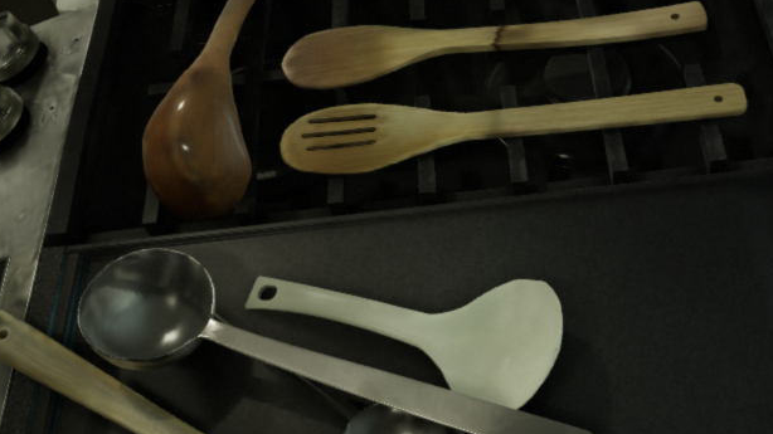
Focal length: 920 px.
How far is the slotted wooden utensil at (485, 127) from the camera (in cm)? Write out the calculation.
Physical size: about 29.8 cm
Opposite edges: (279, 145), (746, 106)
Size in pixels = sqrt((746 - 279)^2 + (145 - 106)^2) = 469 px
Distance = focal length * physical size / size in pixels = 920 * 29.8 / 469 = 58.5 cm
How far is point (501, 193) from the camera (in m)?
0.589
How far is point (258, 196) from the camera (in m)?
0.652
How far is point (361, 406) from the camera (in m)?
0.500
